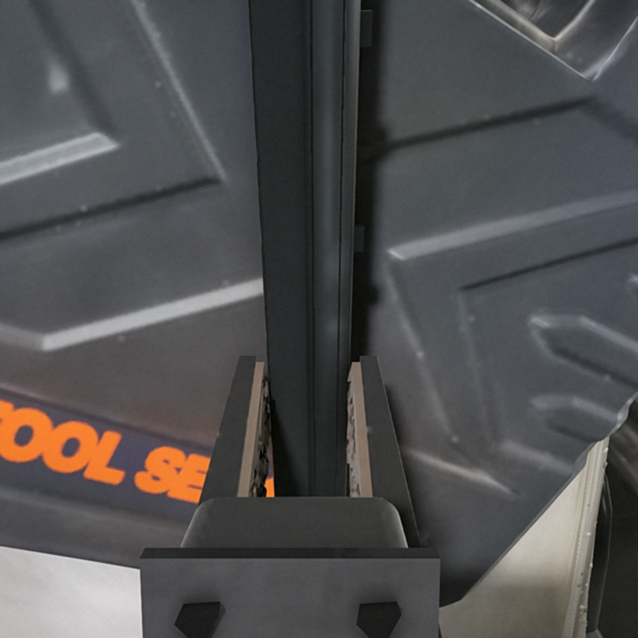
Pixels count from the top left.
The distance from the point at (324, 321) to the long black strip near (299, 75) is 5.2 cm.
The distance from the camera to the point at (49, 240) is 16.2 cm.
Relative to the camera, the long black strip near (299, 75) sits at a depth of 12.2 cm.
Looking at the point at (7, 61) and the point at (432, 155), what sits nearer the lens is the point at (7, 61).
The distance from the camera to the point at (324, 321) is 14.8 cm.
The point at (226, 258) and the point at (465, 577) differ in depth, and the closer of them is the point at (226, 258).
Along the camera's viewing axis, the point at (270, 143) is 12.8 cm out.
